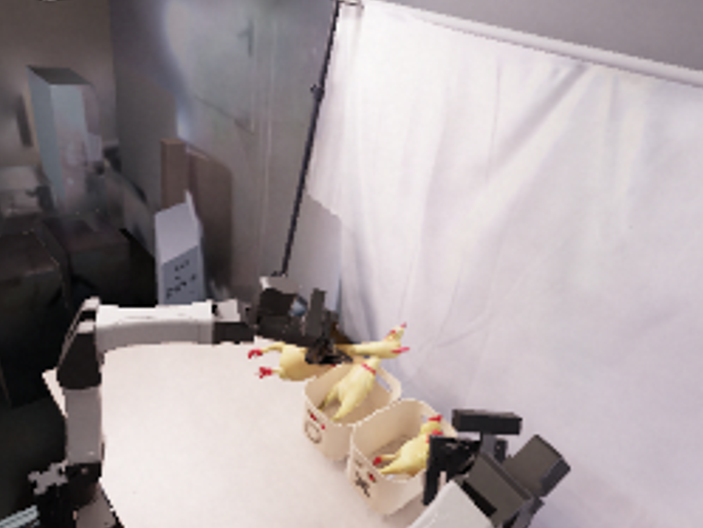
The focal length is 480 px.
Prompt: what is distance of the spot at pixel x=515, y=464 to the camera
Response: About 55.6 cm.

Prompt: Depth reading at the yellow rubber chicken at pixel x=300, y=371?
Response: About 96.6 cm.

Prompt: Does the spot at pixel x=249, y=306 fall at a range of less than 70 cm from the camera?
Response: Nope.

Prompt: How far apart are the spot at pixel x=238, y=495 and the yellow rubber chicken at pixel x=300, y=371 in real space, point to point?
Response: About 35.6 cm.

Prompt: How much further from the camera does the spot at pixel x=303, y=481 appear to be than the spot at pixel x=74, y=354?
Response: About 37.0 cm.

Prompt: distance camera the spot at pixel x=292, y=399
Response: About 134.5 cm.

